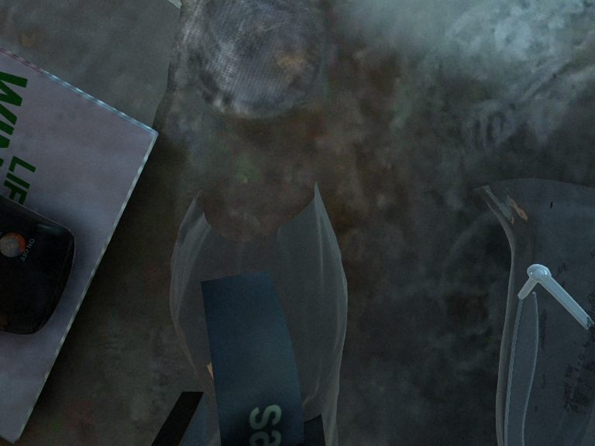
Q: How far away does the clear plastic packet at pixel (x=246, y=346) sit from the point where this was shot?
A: 9.5 cm
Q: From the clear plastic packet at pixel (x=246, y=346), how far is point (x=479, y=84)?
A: 16.7 cm
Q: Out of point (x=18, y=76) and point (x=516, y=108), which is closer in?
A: point (x=18, y=76)
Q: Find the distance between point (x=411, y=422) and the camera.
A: 20.7 cm
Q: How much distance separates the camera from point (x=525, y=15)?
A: 19.6 cm
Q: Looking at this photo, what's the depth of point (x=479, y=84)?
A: 19.8 cm
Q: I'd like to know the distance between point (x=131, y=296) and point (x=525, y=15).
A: 22.3 cm
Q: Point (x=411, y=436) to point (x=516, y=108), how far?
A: 16.2 cm
